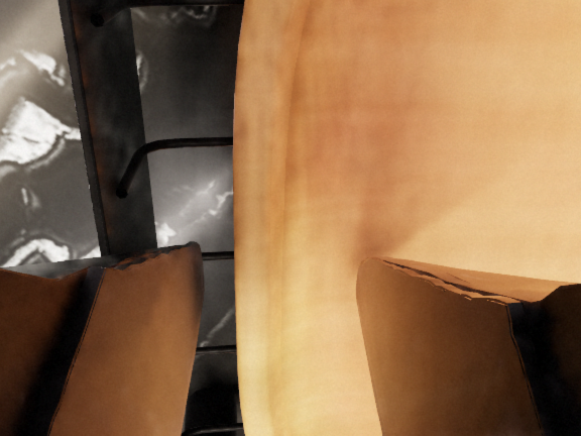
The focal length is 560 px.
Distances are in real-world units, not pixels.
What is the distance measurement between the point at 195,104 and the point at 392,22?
69 millimetres

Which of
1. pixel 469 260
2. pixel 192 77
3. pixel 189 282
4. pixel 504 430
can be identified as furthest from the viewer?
pixel 192 77

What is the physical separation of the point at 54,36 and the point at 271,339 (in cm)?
9.2

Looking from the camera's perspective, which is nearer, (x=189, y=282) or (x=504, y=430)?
(x=504, y=430)

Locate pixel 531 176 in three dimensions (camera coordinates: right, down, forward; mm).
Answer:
(49, -9, 115)

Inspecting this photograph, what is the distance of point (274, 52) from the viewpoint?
8.9cm

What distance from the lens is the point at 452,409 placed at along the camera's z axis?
61 mm

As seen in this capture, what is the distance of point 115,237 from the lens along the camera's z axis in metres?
0.092

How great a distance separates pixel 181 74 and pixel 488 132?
0.261 ft

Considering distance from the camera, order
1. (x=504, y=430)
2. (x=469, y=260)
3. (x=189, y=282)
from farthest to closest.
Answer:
(x=469, y=260)
(x=189, y=282)
(x=504, y=430)

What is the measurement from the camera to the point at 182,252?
0.093 meters

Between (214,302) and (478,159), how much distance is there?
0.100 metres

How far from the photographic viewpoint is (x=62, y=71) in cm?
14.3

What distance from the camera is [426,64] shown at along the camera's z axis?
0.102m

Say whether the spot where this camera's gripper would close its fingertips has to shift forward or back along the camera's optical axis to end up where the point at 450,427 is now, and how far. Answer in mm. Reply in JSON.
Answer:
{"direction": "back", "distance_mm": 49}

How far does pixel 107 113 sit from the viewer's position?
3.54 inches

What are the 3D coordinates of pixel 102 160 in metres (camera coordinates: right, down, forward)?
(-0.029, -0.009, 0.085)

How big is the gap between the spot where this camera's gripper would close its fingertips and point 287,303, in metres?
0.017

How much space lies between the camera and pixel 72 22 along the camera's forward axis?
72 mm

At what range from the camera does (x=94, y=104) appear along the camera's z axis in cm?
8.1

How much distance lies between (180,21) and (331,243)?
6.9 cm

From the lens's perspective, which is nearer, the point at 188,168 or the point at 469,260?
the point at 469,260

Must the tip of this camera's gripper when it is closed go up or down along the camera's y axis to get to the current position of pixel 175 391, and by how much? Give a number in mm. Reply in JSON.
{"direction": "down", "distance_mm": 22}

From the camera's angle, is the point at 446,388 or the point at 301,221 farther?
the point at 301,221

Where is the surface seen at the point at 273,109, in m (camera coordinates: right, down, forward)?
(-0.003, -0.018, 0.094)

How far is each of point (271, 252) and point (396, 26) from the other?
4.7 cm

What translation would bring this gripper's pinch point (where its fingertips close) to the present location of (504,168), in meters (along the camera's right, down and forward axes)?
(0.045, -0.016, 0.004)
